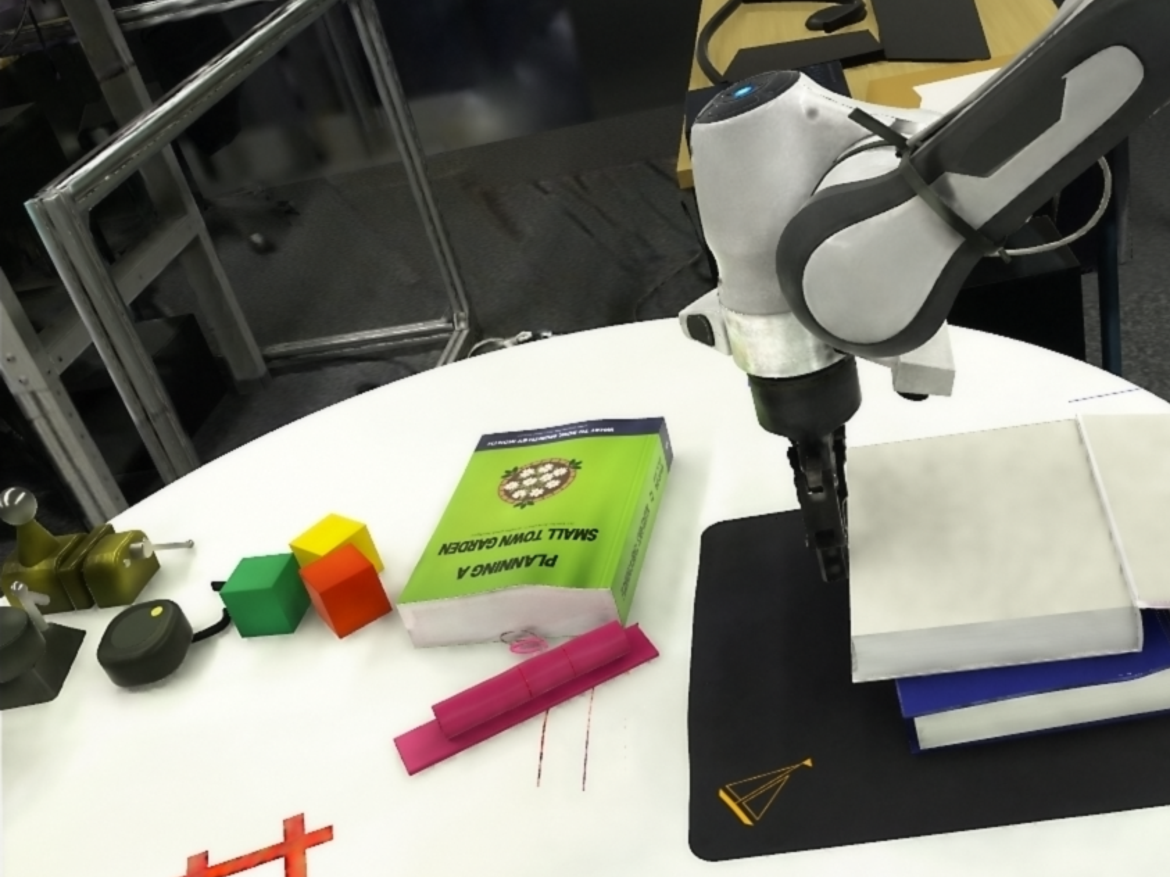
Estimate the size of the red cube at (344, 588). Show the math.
Actual size ≈ 6.9 cm
Endpoints: (327, 553), (363, 625)
Apparent size = √((363 − 327)² + (625 − 553)²) = 80 px
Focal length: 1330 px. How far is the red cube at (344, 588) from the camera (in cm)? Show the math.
Distance from the camera = focal length × actual size / apparent size = 1330 × 6.9 / 80 = 114.7 cm
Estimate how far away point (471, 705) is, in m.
0.960
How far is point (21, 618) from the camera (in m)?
1.136
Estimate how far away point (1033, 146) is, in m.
0.659
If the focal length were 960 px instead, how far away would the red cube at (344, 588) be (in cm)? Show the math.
Distance from the camera = focal length × actual size / apparent size = 960 × 6.9 / 80 = 82.8 cm
